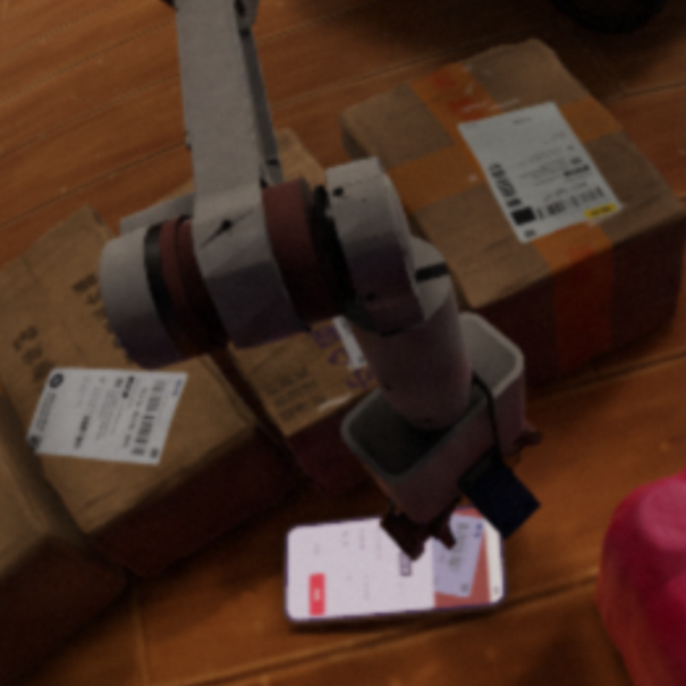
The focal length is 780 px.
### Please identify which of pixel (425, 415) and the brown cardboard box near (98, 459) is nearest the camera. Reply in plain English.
Comparing how far pixel (425, 415) and the brown cardboard box near (98, 459) are from the camera, the nearer is pixel (425, 415).

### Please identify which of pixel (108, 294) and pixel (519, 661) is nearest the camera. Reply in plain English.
Comparing how far pixel (108, 294) and pixel (519, 661) are from the camera, the nearer is pixel (108, 294).

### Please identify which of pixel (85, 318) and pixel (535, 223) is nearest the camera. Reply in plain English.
Comparing how far pixel (85, 318) and pixel (535, 223) are from the camera, the nearer is pixel (535, 223).

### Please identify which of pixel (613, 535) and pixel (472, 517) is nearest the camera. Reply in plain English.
Comparing how far pixel (613, 535) and pixel (472, 517) are from the camera, the nearer is pixel (613, 535).

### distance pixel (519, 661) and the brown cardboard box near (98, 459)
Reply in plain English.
The distance from pixel (519, 661) to the brown cardboard box near (98, 459) is 13.0 inches.

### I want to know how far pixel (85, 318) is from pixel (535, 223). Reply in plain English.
Straight-line distance, pixel (85, 318) to pixel (535, 223): 14.2 inches.

